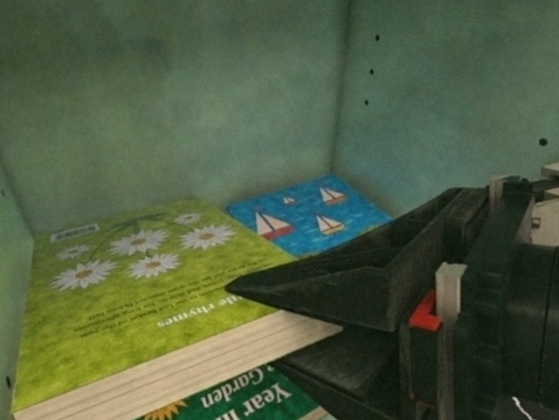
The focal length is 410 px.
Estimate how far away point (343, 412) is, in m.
0.156
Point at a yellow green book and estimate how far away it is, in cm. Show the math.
Pixel: (117, 310)
Edges: (18, 356), (276, 245)
Span in the image = √((276 − 18)² + (356 − 245)²) = 281 px
Real span ≈ 13.0 cm
Distance = focal length × real span / span in the image = 410 × 13.0 / 281 = 19.0 cm
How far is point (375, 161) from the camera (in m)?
0.396
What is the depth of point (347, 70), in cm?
39.5
